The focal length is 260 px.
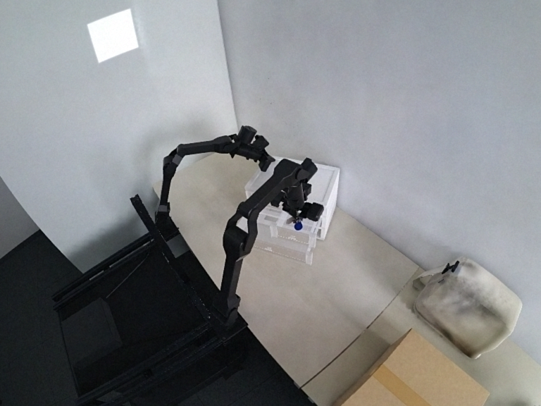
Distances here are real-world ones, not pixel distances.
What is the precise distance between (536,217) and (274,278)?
96.5 cm

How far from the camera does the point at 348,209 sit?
3.923 feet

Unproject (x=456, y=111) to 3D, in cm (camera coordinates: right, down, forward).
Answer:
(51.9, -25.7, 55.2)

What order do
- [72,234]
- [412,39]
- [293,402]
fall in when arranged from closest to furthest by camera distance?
[412,39] → [293,402] → [72,234]

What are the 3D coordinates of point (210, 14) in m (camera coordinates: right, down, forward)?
(-0.339, -1.061, 1.141)

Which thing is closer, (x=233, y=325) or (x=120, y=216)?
(x=233, y=325)

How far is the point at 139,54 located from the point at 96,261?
1413 mm

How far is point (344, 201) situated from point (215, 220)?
2.094 ft

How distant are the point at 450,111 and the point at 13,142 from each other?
1.855m

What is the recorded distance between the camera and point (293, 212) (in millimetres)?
919

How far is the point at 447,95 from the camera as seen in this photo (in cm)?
55.0

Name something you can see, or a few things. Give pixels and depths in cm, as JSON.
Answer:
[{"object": "bag", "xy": [461, 291], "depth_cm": 61.1}]

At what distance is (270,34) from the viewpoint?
0.977m

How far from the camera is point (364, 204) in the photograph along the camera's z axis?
108.3cm

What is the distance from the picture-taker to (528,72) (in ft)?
1.050

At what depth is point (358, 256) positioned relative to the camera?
1.035 meters

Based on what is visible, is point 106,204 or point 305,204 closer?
point 305,204

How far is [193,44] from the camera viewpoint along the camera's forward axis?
120.1 cm
